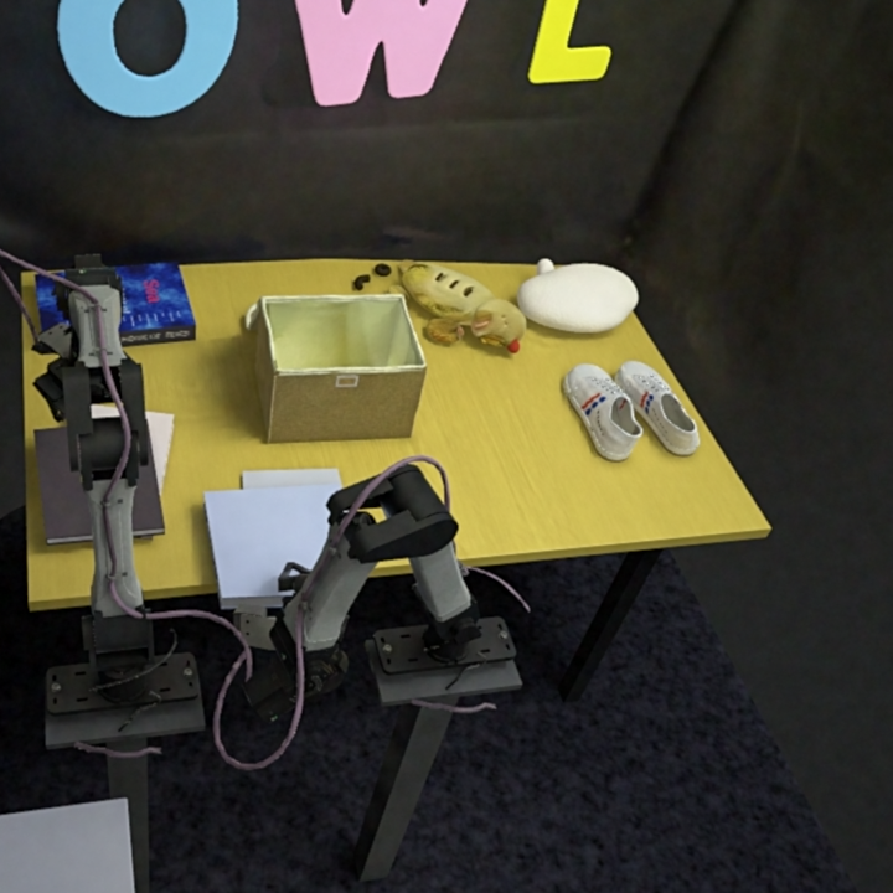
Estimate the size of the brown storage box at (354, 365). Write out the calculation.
True size ~ 31.0 cm
Edge pixels: (255, 370), (426, 363)
Size in pixels = sqrt((426 - 255)**2 + (370 - 363)**2) = 171 px
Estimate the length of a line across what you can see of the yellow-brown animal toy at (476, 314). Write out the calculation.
True size ~ 23.7 cm
Edge pixels: (412, 295), (525, 329)
Size in pixels = sqrt((525 - 412)**2 + (329 - 295)**2) = 118 px
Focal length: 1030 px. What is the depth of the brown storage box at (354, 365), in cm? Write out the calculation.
Distance from the camera = focal length * true size / size in pixels = 1030 * 31.0 / 171 = 186.7 cm
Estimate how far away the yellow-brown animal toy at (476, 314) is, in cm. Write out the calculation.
Distance from the camera = focal length * true size / size in pixels = 1030 * 23.7 / 118 = 206.9 cm
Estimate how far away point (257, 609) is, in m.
1.44
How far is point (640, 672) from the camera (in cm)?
241.7
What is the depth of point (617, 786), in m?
2.21
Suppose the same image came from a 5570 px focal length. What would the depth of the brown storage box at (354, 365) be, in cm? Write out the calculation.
Distance from the camera = focal length * true size / size in pixels = 5570 * 31.0 / 171 = 1009.8 cm
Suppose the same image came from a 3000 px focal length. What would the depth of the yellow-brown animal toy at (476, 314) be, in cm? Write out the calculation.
Distance from the camera = focal length * true size / size in pixels = 3000 * 23.7 / 118 = 602.5 cm
